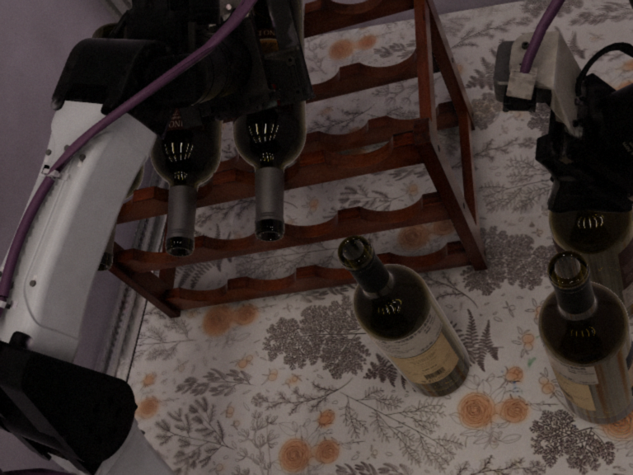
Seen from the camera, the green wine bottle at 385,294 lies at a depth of 73 cm.
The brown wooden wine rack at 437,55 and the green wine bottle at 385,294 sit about 34 cm from each other.
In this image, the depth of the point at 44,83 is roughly 109 cm.
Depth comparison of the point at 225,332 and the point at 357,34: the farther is the point at 357,34.
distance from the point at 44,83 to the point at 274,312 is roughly 44 cm
